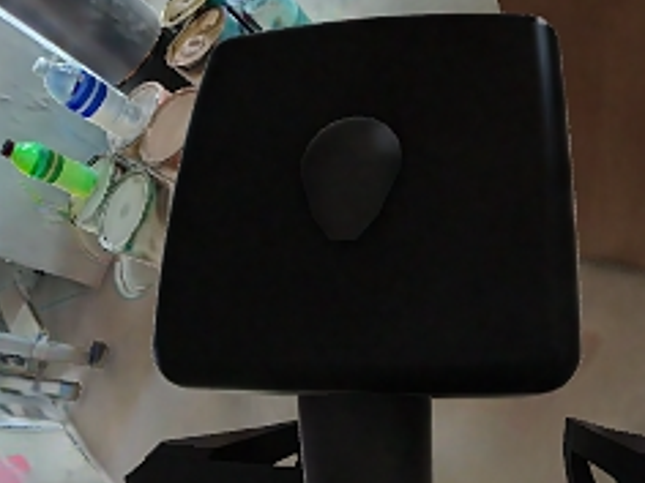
* **farther object (pixel <263, 244> | the green drink bottle at <39, 159>):** green drink bottle at <39, 159>
* **the clear water bottle at <66, 83> depth (centimetres):** 81.5
* **camera depth of pixel <547, 334> (centimetres):** 3.6
* **dist pixel <263, 244> to the green drink bottle at <39, 159> (centimetres):** 99.0
* **3D dist pixel <547, 334> to the clear water bottle at <66, 83> (centimetres):** 97.3
* **pixel <192, 58> behind pixel <643, 85> (depth) (centimetres):** 68.2
